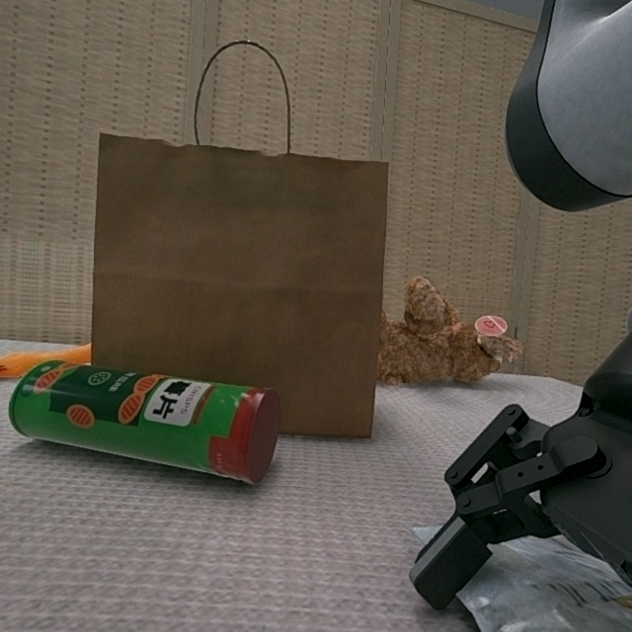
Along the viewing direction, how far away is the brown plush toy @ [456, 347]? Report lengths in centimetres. 67.3 centimetres or so.
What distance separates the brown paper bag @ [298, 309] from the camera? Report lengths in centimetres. Roughly 36.0 centimetres from the viewpoint.
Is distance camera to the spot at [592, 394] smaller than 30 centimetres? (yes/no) Yes
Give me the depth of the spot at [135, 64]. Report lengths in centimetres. 80.2 centimetres.
